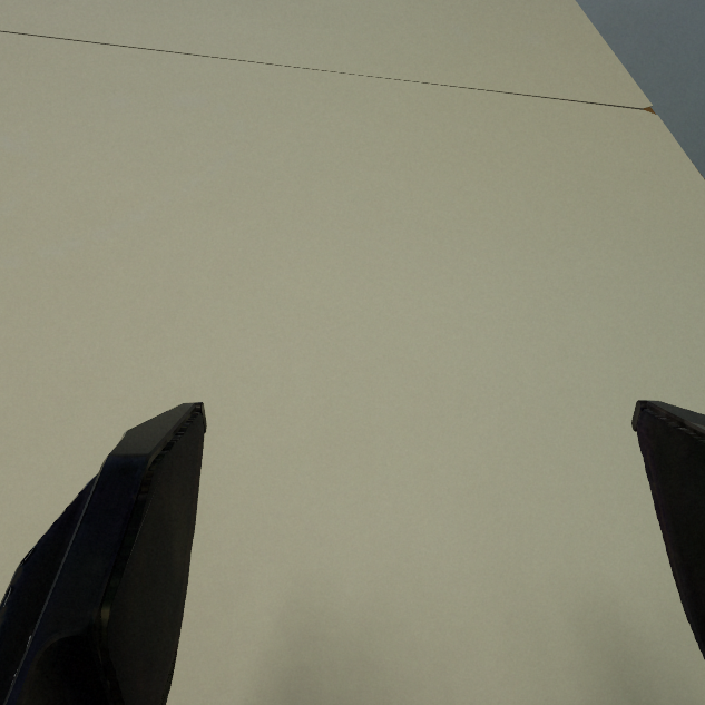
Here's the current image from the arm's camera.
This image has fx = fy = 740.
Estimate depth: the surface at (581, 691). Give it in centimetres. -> 19.7 centimetres.
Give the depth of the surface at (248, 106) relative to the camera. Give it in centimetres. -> 45.4 centimetres.
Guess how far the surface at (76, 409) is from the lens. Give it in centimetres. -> 25.1 centimetres.
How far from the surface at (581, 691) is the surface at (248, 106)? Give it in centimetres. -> 37.4 centimetres.
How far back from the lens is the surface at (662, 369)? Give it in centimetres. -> 30.6 centimetres.
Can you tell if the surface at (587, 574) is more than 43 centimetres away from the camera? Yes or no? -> No.
